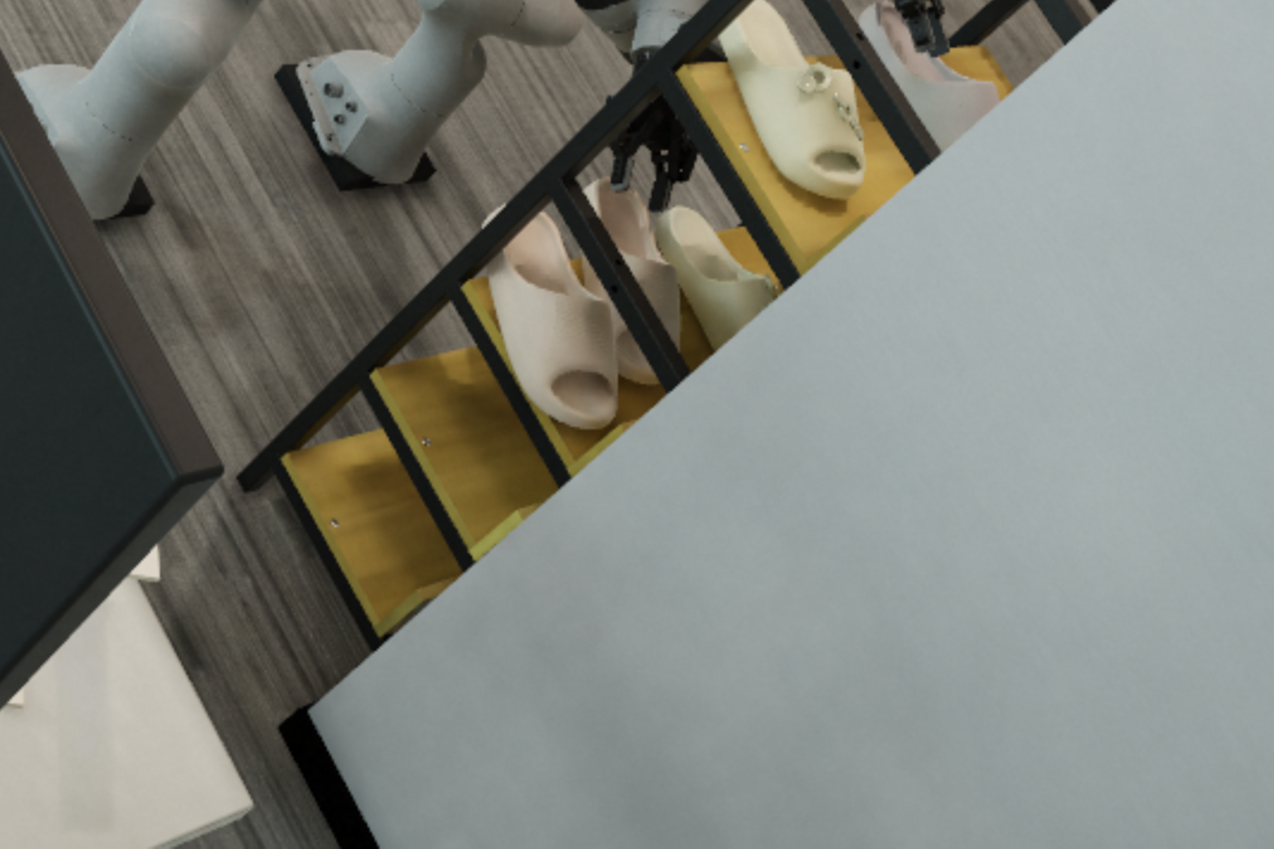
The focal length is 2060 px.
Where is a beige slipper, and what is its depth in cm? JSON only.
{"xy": [578, 344], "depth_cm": 215.1}
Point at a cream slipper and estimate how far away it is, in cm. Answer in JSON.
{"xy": [790, 106], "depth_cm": 198.7}
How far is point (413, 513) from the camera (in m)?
2.48
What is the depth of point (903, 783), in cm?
180.3
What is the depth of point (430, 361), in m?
2.36
